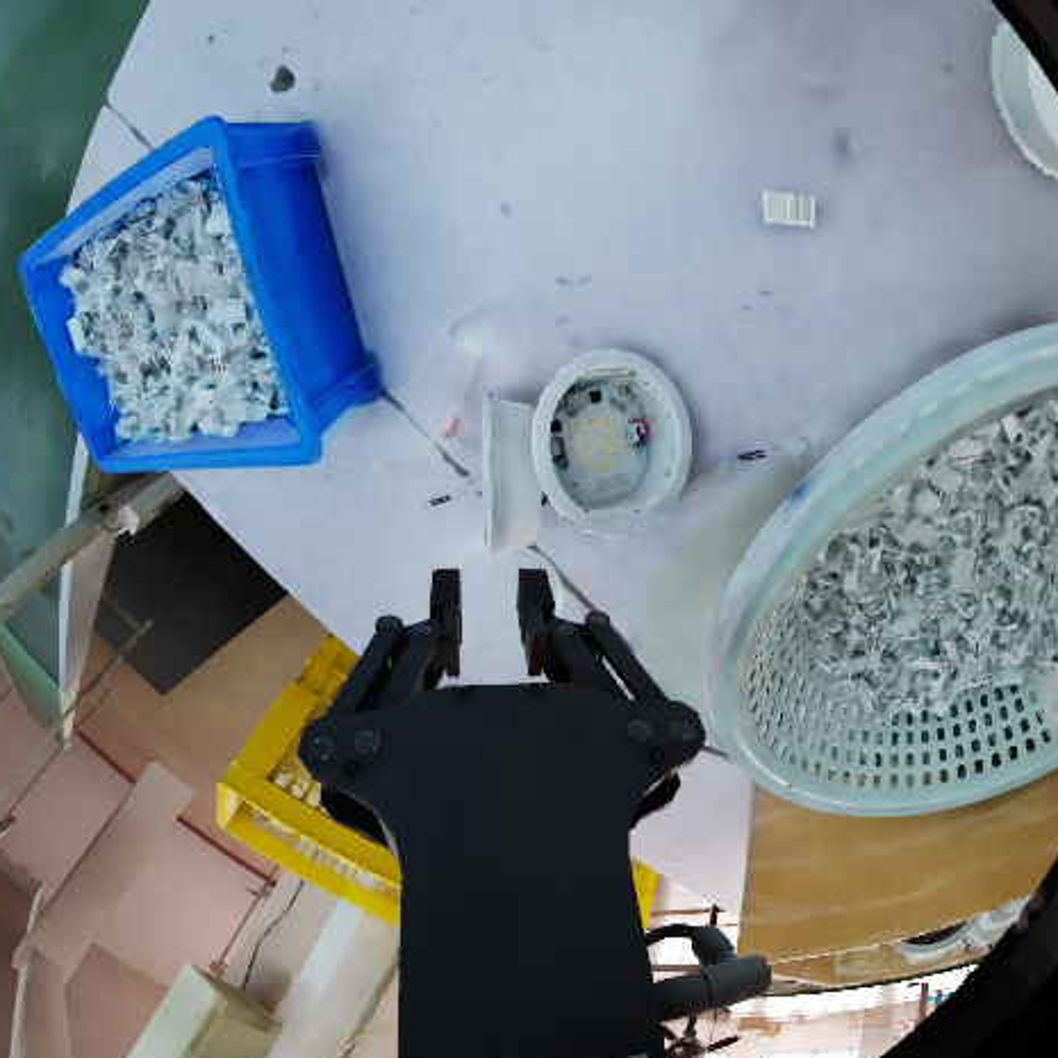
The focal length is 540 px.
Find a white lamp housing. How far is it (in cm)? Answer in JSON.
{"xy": [572, 444], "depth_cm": 21.9}
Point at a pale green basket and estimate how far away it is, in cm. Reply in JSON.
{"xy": [945, 419], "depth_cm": 10.4}
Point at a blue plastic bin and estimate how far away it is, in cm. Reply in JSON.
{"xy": [265, 217], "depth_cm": 18.4}
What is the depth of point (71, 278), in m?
0.237
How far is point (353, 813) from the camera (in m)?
0.111
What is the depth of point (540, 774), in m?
0.100
